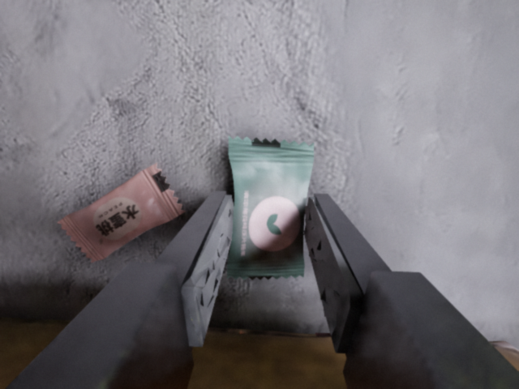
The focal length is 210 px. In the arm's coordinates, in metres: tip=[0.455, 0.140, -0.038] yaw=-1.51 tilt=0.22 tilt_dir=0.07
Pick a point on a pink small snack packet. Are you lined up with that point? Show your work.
Pink small snack packet: pixel (99, 239)
Going straight down, the gripper lands at: (269, 205)
Gap right in the picture ≈ -0.069 m
Gap up in the picture ≈ -0.016 m
Picture right, in the arm's axes = (cos(yaw), sin(yaw)) = (cos(-1.51), sin(-1.51)) = (0.061, -0.998)
Picture up, in the arm's axes = (-sin(yaw), cos(yaw)) = (0.998, 0.061)
Move = gap right * picture right + gap up * picture up = -0.069 * (0.061, -0.998) + (-0.016) * (0.998, 0.061) = (-0.020, 0.068) m
Goal = tip + move = (0.455, 0.140) + (-0.020, 0.068) = (0.435, 0.208) m
Length of the move = sqrt((-0.020)^2 + 0.068^2) = 0.071 m
Lined up (within 0.02 m)? 0.071 >= 0.02, so no
